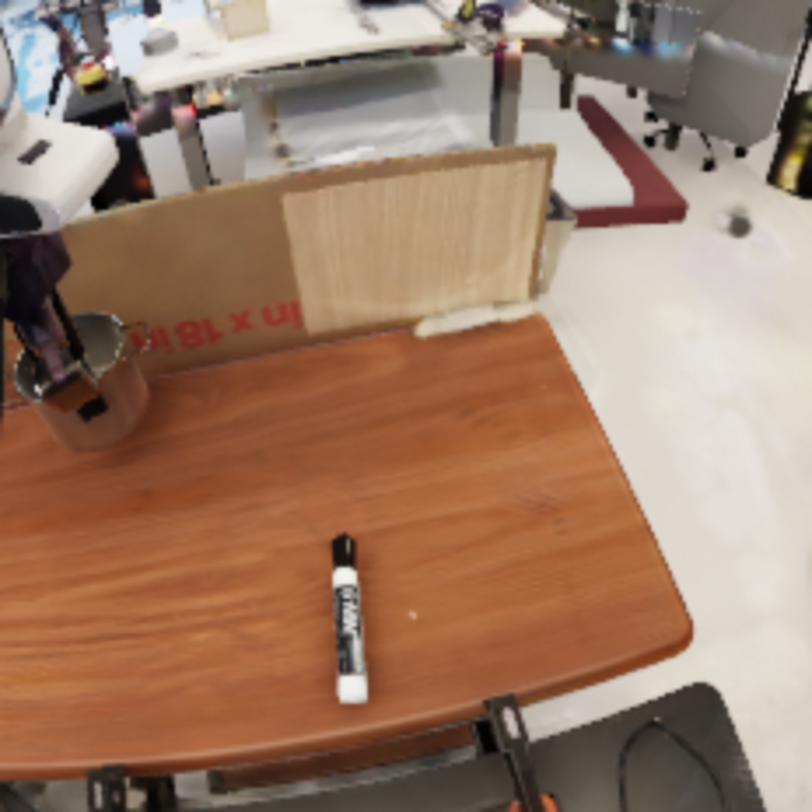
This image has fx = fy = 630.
- So how far away from us is the cardboard backdrop @ x=166, y=264 in this picture?
- 48.6 centimeters.
- Along whichever side is longest, how long is the brown cardboard panel @ x=463, y=250?
- 21.3 centimeters.
- How far is the brown cardboard panel @ x=463, y=250 from where the picture was taken?
- 54.8 centimeters.
